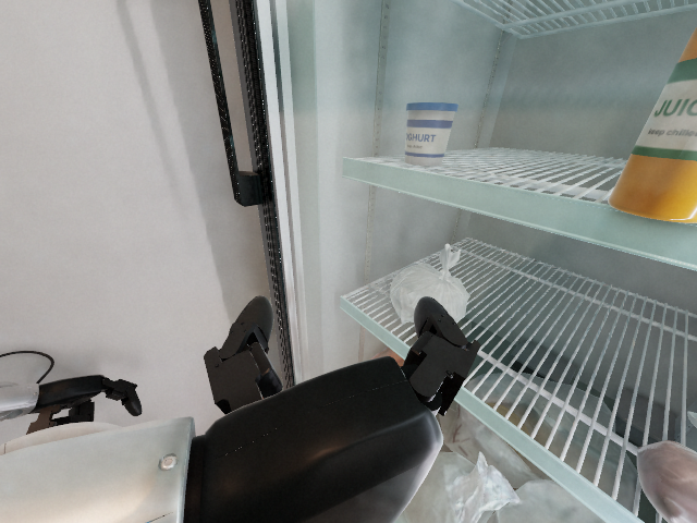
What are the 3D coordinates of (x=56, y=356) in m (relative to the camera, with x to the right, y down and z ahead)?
(-0.569, 0.185, 0.504)

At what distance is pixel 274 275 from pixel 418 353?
14.43 inches

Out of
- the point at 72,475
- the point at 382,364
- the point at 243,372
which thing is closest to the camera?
the point at 72,475

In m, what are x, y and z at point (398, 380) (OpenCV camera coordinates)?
(0.019, 0.046, 0.100)

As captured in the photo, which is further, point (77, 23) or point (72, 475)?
point (77, 23)

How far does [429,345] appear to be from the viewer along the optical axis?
0.128 meters

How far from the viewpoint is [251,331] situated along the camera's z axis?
151mm

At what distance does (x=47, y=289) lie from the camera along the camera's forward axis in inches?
18.07

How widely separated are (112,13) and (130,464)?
23.82 inches

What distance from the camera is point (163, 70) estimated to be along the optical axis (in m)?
0.444

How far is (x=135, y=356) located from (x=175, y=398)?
0.186m

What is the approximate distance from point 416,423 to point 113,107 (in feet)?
2.003

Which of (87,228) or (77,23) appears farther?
(87,228)

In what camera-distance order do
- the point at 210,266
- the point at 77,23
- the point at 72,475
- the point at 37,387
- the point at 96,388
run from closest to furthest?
the point at 72,475
the point at 77,23
the point at 37,387
the point at 96,388
the point at 210,266

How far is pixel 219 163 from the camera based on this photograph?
551mm

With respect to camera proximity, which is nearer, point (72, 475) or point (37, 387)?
point (72, 475)

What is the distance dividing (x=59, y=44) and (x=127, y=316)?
0.469 m

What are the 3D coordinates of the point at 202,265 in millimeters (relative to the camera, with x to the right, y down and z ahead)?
(-344, 9, 610)

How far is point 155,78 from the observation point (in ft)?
1.448

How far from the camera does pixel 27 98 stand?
36.9 centimetres

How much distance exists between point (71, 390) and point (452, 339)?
2.045 ft

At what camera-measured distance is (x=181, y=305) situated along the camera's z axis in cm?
61.6

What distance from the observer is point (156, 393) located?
66.3cm
